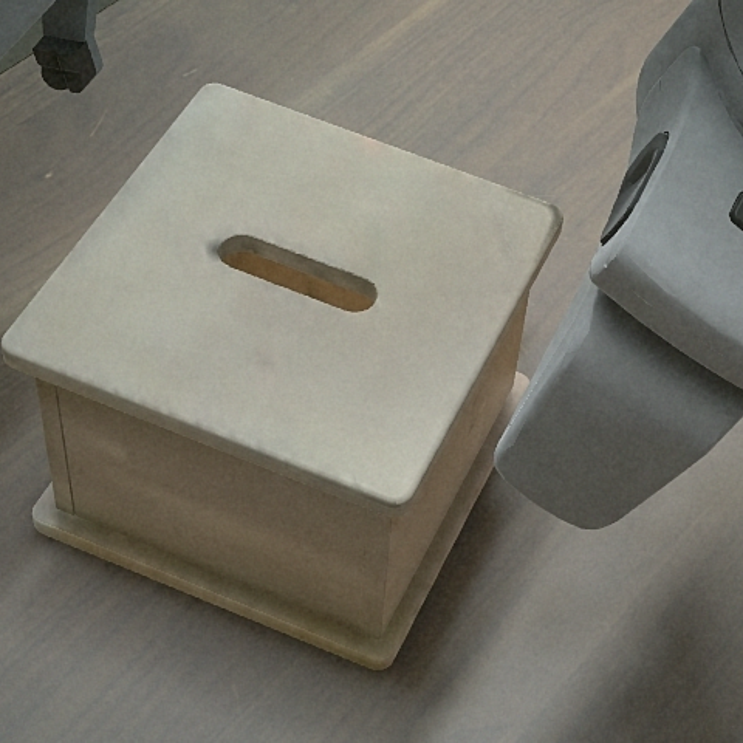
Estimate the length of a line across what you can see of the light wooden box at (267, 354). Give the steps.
Actual span ≈ 18.3 cm
Edge pixels: (172, 586), (359, 133)
Span in the image = √((359 − 172)² + (586 − 133)²) = 490 px
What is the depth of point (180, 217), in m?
0.636
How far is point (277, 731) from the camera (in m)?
0.636
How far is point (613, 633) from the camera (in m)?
0.678
